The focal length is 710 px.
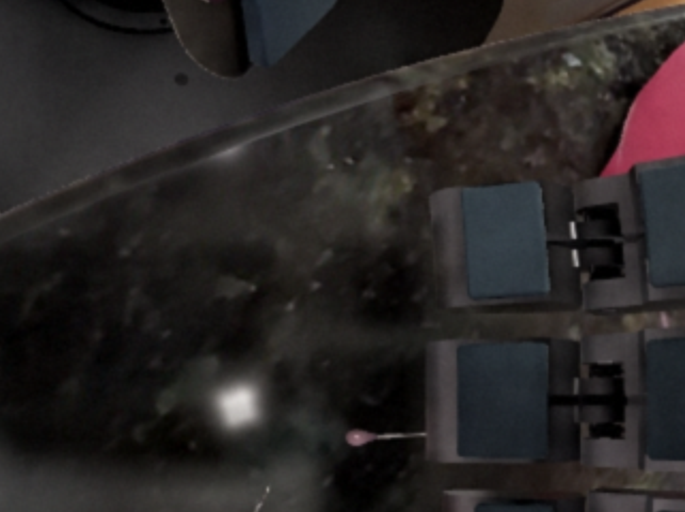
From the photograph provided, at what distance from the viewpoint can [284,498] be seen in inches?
6.16

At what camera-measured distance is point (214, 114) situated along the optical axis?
62.6 centimetres

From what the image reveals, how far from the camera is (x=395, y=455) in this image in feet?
0.55

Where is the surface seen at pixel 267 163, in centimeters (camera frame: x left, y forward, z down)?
(1.7, 16.6, -2.2)

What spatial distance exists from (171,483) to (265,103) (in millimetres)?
536

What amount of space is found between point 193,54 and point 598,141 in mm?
138

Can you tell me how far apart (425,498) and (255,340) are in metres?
0.06

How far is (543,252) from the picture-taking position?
0.13m

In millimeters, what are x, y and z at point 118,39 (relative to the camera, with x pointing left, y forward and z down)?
(194, 601, -201)

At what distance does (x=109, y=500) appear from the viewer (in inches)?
5.55

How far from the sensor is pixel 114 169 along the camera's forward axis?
0.15m

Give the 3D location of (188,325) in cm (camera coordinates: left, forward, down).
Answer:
(3.4, 15.4, 1.5)

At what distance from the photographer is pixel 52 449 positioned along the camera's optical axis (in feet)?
0.45

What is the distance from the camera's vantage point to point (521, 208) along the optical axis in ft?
0.44

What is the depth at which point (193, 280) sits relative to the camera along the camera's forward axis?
156 mm
